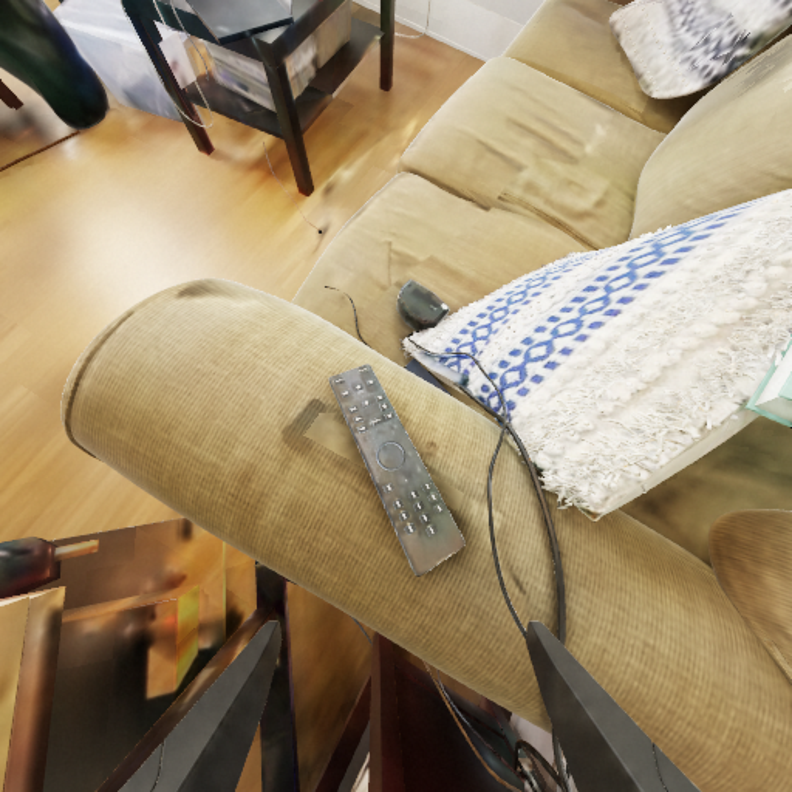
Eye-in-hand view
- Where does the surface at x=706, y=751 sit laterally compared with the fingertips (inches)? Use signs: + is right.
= +8.8
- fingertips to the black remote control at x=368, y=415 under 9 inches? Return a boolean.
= true
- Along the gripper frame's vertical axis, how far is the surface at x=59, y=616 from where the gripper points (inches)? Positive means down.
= +4.9
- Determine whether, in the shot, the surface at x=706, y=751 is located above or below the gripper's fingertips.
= below
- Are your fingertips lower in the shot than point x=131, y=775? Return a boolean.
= false
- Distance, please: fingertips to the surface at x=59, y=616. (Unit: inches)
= 12.6
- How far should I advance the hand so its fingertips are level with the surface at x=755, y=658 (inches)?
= 3.3
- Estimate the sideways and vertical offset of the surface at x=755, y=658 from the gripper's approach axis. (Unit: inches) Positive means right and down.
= +10.8, +5.7
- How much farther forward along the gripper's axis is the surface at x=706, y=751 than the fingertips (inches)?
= 2.3
